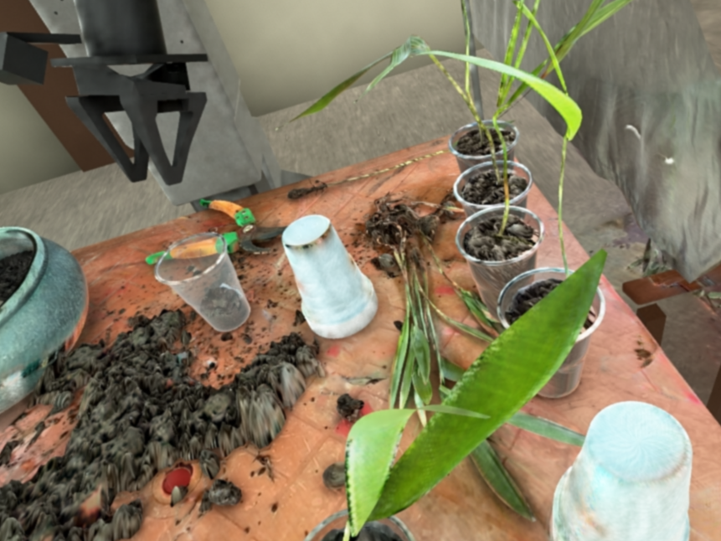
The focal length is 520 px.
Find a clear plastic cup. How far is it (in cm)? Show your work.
Pixel: (195, 257)
Edge pixels: (174, 244), (250, 309)
Size in pixels = sqrt((250 - 174)^2 + (309 - 244)^2) = 100 px
Actual size: about 10.1 cm
Depth = focal length * actual size / size in pixels = 520 * 10.1 / 100 = 52.5 cm
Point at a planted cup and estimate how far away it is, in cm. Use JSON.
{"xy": [502, 243], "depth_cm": 42.6}
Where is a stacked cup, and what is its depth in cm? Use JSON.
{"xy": [599, 502], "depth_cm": 24.5}
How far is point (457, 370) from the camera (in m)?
0.427
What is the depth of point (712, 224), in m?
0.562
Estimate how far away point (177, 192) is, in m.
0.896
